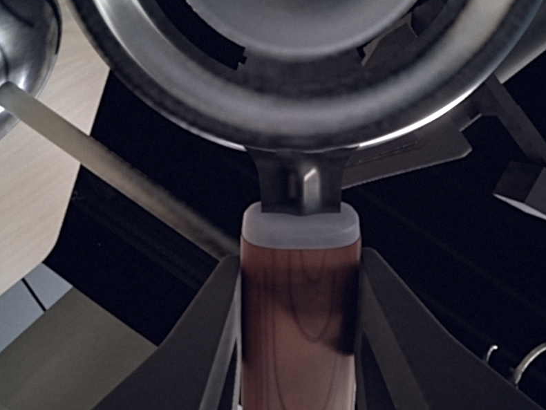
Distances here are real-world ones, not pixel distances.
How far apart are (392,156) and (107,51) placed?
21.5 centimetres

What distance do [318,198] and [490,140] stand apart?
1.37 m

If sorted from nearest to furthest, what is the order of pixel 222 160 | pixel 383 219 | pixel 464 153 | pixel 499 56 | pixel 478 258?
1. pixel 499 56
2. pixel 464 153
3. pixel 478 258
4. pixel 383 219
5. pixel 222 160

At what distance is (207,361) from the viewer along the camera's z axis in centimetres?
7.6

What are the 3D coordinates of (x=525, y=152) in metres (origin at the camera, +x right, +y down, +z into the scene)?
(0.144, -0.030, 0.340)

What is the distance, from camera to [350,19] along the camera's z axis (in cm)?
9.9

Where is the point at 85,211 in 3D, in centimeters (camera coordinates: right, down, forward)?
(-50.9, 1.7, 162.9)

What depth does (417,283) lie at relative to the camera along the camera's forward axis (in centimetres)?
159.9

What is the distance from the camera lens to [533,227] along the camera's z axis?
4.604 ft

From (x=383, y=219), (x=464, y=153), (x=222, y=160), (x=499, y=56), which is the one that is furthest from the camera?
(x=222, y=160)

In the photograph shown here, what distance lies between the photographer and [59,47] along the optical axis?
17.80 inches

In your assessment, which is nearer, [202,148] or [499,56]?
[499,56]

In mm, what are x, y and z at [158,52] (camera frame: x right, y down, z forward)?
(-18, -24, 94)

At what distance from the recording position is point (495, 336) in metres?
1.58

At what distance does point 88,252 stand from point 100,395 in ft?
1.61

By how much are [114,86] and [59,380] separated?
90.4 centimetres

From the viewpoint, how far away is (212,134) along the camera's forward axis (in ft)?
0.32

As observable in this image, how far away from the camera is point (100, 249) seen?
169.5 cm

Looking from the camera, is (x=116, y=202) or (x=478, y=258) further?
(x=116, y=202)

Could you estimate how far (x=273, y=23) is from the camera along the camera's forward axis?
0.10 metres

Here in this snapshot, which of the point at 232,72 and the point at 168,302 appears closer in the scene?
the point at 232,72

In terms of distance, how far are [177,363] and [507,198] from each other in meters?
0.30

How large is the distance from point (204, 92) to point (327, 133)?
21 mm
